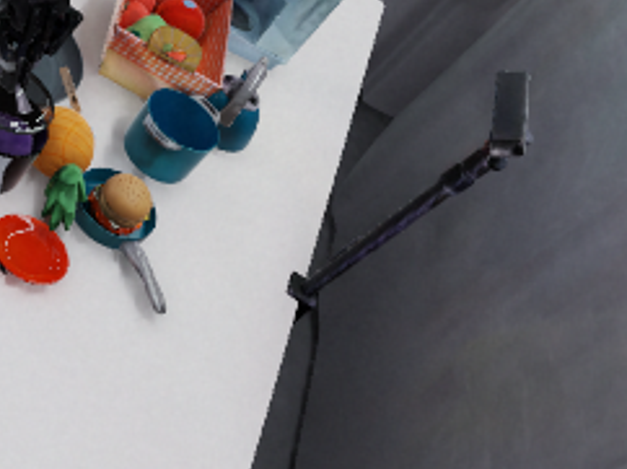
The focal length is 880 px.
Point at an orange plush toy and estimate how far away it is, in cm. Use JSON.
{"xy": [58, 156], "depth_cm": 105.3}
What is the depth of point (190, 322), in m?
1.093
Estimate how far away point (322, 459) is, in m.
1.943
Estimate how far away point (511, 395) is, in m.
1.498
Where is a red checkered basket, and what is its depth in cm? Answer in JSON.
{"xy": [143, 66], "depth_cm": 126.9}
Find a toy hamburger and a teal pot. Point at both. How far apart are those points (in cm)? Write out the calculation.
Toy hamburger: pixel (125, 205), depth ≈ 106.4 cm
Teal pot: pixel (187, 120), depth ≈ 126.9 cm
Gap across the image ≈ 14.2 cm
Depth gap = 126.9 − 106.4 = 20.5 cm
Straight-line distance = √(gap across the image² + depth gap²) = √(14.2² + 20.5²) = 24.9 cm
